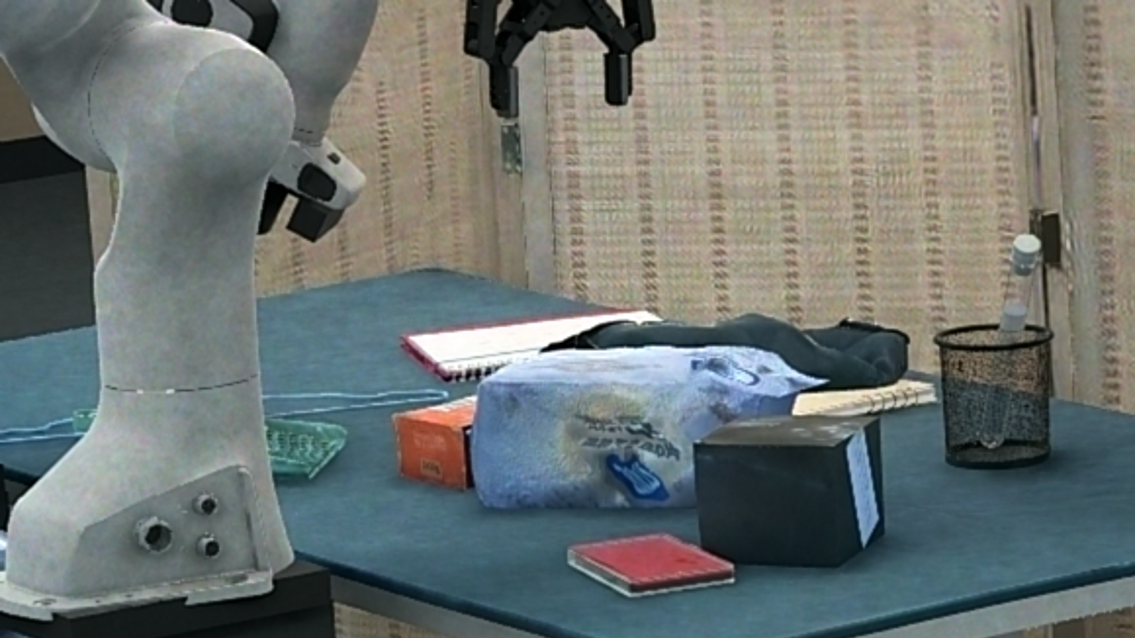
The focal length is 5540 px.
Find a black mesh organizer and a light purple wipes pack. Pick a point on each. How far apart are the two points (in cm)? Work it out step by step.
Black mesh organizer: pixel (1000, 427), depth ≈ 416.3 cm
Light purple wipes pack: pixel (570, 433), depth ≈ 409.6 cm
Gap across the image ≈ 32.1 cm
Depth gap = 416.3 − 409.6 = 6.7 cm
Distance = √(gap across the image² + depth gap²) = √(32.1² + 6.7²) = 32.8 cm
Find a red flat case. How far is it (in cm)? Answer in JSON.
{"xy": [623, 570], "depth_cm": 385.4}
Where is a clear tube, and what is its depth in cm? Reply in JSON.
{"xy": [1016, 292], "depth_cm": 411.0}
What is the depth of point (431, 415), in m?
4.23
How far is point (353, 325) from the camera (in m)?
4.89
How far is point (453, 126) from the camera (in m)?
5.09
